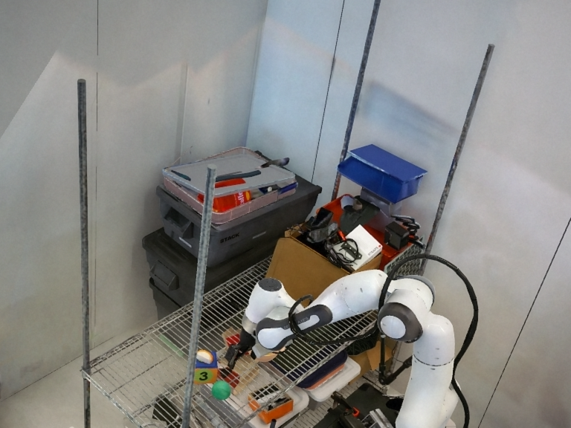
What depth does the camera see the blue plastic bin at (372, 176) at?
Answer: Estimated at 10 feet.
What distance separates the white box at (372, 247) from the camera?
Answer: It's roughly 10 feet from the lens.
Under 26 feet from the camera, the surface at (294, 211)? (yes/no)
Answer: yes
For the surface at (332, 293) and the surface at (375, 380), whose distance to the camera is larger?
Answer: I'd go with the surface at (375, 380).
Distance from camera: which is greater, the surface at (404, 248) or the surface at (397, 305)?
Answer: The surface at (404, 248) is the farther one.
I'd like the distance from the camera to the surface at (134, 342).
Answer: That's 9 feet.
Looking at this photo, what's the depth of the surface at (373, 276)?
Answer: It's about 7 feet away.
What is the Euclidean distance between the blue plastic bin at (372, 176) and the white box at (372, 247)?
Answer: They're about 1 foot apart.
